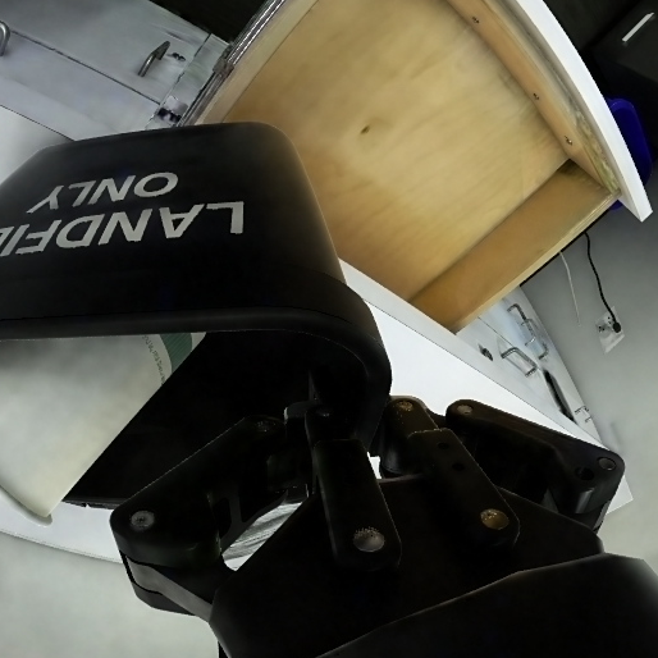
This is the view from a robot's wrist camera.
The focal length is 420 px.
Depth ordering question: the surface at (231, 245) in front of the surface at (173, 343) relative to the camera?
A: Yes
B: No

A

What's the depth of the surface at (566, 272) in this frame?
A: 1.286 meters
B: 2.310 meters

A

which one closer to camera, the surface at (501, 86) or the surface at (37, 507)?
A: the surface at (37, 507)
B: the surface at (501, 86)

A

